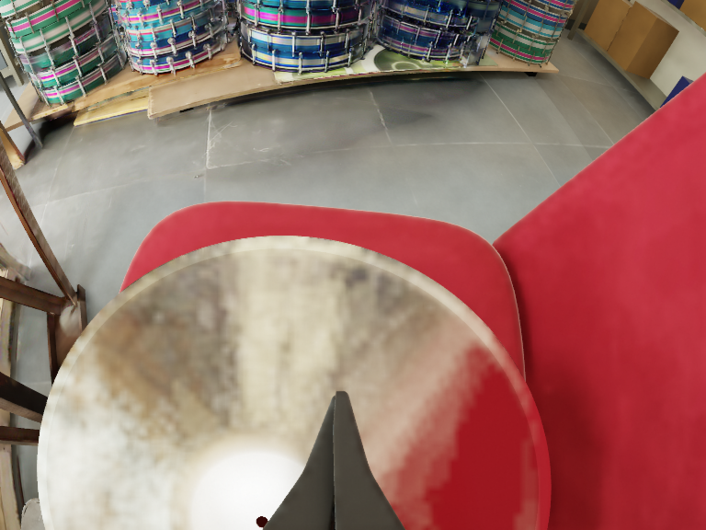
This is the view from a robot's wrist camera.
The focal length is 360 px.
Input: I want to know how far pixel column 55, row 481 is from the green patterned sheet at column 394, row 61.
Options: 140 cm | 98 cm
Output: 140 cm
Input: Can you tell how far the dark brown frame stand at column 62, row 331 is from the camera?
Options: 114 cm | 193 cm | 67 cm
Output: 67 cm
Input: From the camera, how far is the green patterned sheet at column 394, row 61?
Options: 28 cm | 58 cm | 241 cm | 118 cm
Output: 118 cm
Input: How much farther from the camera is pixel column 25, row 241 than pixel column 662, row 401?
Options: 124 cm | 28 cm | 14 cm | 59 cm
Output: 59 cm
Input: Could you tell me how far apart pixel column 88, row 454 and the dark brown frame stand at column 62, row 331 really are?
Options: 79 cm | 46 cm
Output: 79 cm
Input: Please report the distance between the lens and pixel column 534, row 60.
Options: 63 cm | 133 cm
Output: 133 cm
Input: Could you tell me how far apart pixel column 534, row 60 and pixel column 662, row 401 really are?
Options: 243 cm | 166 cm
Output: 166 cm
